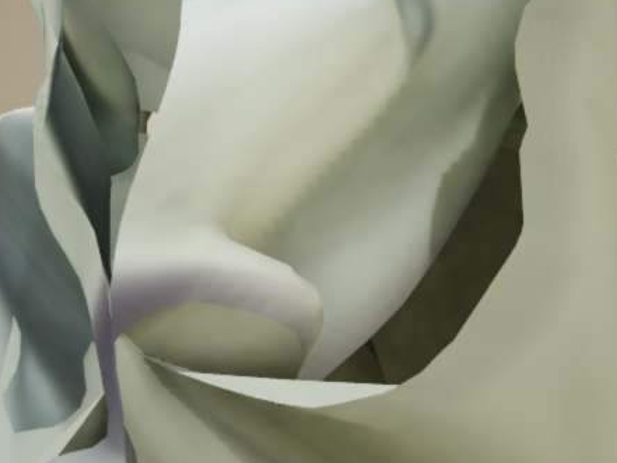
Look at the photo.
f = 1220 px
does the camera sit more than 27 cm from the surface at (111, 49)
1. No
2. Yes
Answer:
1.
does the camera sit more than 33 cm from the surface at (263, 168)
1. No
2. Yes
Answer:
1.
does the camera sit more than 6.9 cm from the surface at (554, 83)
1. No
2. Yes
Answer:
2.
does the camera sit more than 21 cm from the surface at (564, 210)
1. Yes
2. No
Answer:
2.
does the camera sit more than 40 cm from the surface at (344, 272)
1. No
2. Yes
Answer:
1.
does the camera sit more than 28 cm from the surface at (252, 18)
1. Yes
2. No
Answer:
2.
